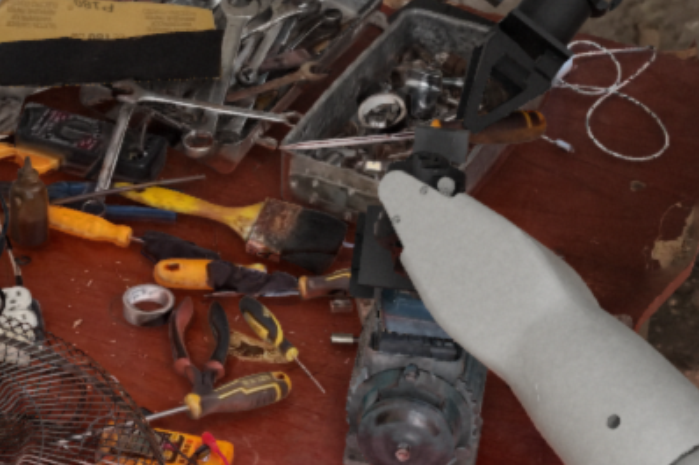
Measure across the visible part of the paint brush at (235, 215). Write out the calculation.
True size ≈ 18.6 cm
Endpoints: (151, 187), (340, 250)
Size in pixels = √((340 − 151)² + (250 − 187)²) = 199 px
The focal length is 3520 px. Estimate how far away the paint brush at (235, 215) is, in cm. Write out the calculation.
Depth = focal length × true size / size in pixels = 3520 × 18.6 / 199 = 329.0 cm
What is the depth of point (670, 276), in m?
3.159
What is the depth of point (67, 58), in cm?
321.8
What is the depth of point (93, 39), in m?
3.194
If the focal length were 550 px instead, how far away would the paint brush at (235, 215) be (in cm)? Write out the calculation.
Depth = focal length × true size / size in pixels = 550 × 18.6 / 199 = 51.4 cm
